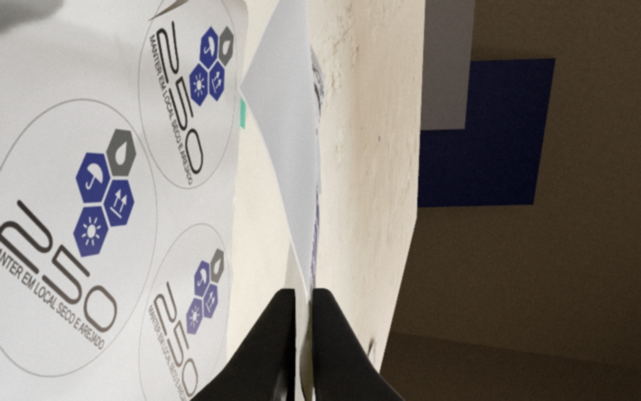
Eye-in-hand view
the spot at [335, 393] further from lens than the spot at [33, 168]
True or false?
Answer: False
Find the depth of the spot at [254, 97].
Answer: 5.5 cm
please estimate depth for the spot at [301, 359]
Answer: 8.1 cm
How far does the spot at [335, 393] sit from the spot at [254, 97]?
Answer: 3.9 cm
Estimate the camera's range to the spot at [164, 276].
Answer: 34.4 cm
